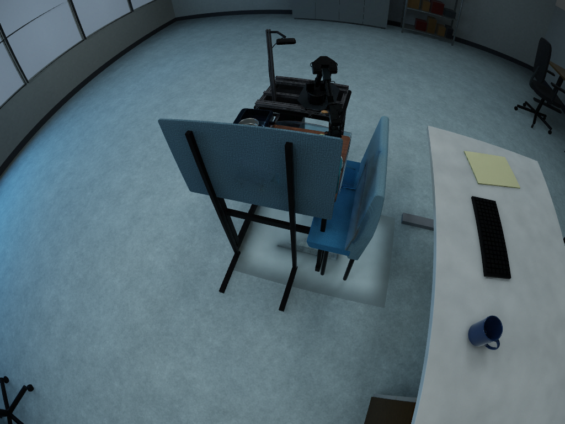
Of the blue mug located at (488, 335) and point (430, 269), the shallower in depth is the blue mug located at (488, 335).
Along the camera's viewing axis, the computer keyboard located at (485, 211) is 0.91 m out.
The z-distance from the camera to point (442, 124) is 2.38 m.
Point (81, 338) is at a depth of 1.37 m.
